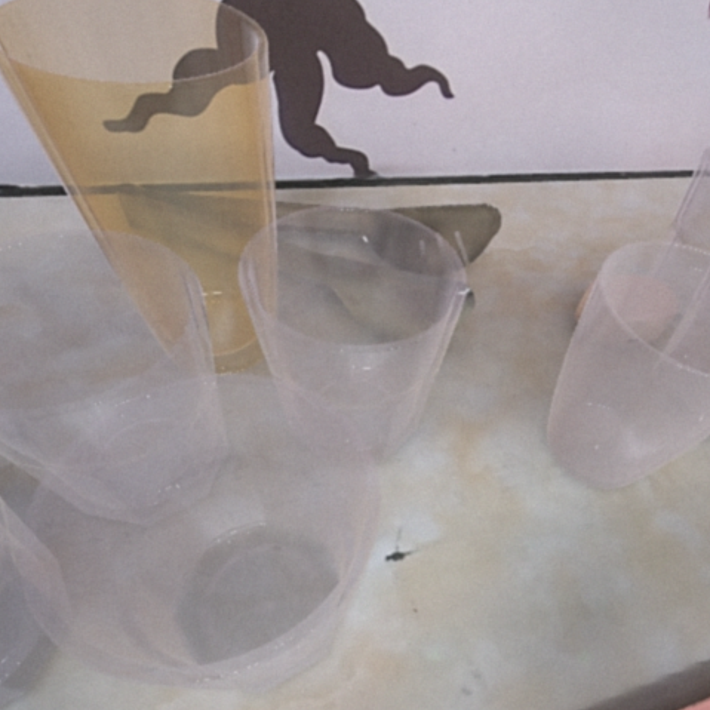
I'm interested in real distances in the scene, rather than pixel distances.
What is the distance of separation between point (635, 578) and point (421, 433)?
0.12m

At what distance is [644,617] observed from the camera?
0.18 meters

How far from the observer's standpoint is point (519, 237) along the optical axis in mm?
369

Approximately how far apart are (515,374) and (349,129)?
0.836 feet

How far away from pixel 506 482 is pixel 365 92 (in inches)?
12.73

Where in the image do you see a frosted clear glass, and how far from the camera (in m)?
(620, 412), 0.177 m

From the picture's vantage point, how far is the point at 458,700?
0.17 m

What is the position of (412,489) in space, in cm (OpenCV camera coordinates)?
(3.0, 6.5, 22.7)

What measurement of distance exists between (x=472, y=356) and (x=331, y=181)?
8.75 inches

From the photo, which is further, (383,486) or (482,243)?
(482,243)

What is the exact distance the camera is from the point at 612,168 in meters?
0.48

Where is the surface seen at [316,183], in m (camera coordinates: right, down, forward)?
(-0.024, -0.134, 0.435)

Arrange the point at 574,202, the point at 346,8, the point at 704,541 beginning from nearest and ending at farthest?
the point at 704,541 < the point at 346,8 < the point at 574,202

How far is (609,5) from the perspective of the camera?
0.40m

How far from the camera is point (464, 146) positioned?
447 mm

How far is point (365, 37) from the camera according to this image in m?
0.39

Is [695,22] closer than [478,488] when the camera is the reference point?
No

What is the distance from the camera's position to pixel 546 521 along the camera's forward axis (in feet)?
0.70
